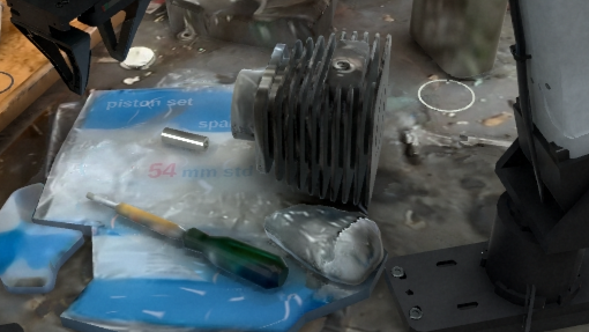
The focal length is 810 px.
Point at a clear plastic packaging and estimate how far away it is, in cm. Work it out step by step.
Position in the image: (332, 238)
Edge pixels: (265, 232), (383, 253)
Size in pixels = √((383 − 265)² + (253 − 232)²) = 120 px
Physical size ≈ 9.1 cm
Depth = focal length × physical size ÷ size in pixels = 810 × 9.1 ÷ 120 = 61.4 cm
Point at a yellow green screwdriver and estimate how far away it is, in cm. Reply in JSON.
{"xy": [230, 260], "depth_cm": 60.3}
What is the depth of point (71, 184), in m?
0.706
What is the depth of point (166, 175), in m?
0.710
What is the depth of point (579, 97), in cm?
45.4
